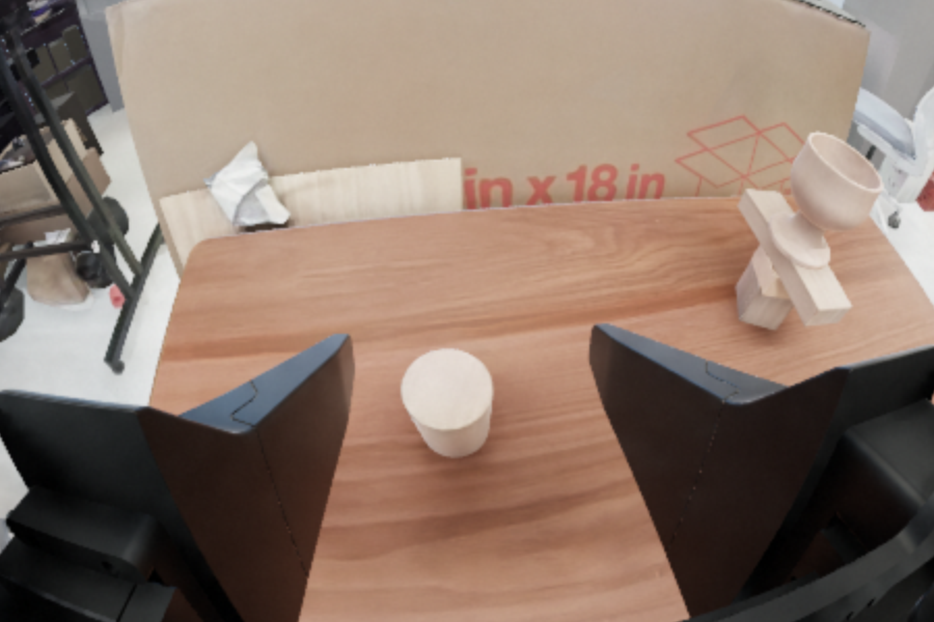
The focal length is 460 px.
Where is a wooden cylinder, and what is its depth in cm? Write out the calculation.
Location: (438, 386)
Opposite edges: (415, 423), (491, 378)
Apparent span = √((491 - 415)² + (423 - 378)²) = 88 px
True span ≈ 3.0 cm
Depth = focal length · true span / apparent span = 460 · 3.0 / 88 = 15.7 cm
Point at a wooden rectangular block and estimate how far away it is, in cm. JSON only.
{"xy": [820, 287], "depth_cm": 17.9}
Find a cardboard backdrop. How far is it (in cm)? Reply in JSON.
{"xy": [661, 98], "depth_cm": 28.4}
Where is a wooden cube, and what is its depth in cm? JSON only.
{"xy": [771, 316], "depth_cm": 22.7}
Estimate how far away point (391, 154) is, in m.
0.293
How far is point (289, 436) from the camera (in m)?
0.069
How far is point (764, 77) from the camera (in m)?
0.274
